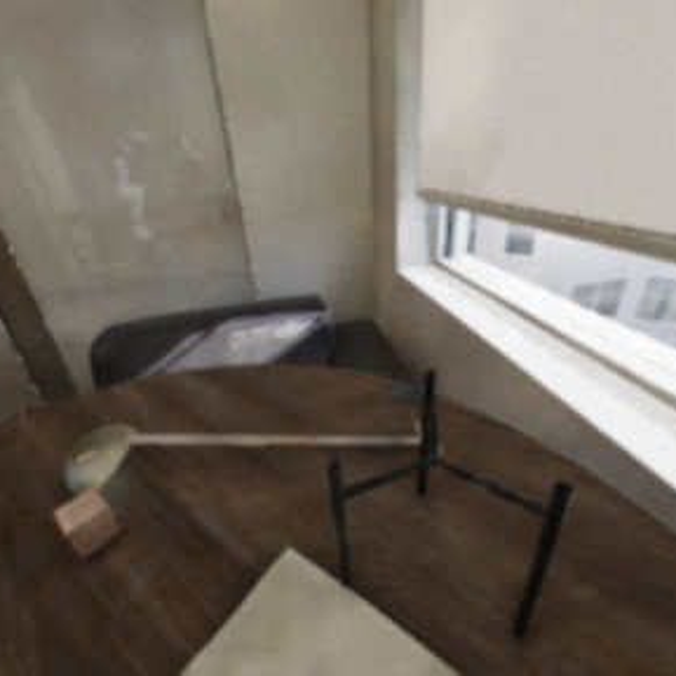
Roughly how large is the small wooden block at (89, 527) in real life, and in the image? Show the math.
True size ≈ 3.9 cm
Edges: (71, 500), (100, 544)
Apparent size = sqrt((100 - 71)^2 + (544 - 500)^2) = 53 px
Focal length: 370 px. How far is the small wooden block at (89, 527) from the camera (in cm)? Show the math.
Distance = focal length * true size / apparent size = 370 * 3.9 / 53 = 27.2 cm
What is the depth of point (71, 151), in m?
1.364
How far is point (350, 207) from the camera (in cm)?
160.6
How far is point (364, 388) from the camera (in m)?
0.415
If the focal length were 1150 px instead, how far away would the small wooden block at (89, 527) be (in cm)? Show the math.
Distance = focal length * true size / apparent size = 1150 * 3.9 / 53 = 84.6 cm
